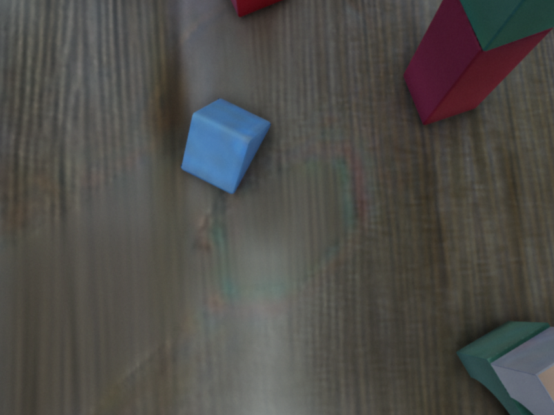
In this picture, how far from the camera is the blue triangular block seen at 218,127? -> 186 mm
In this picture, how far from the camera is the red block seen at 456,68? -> 165 mm
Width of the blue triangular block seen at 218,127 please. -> 33 mm
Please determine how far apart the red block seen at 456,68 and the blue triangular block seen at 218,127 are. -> 102 mm
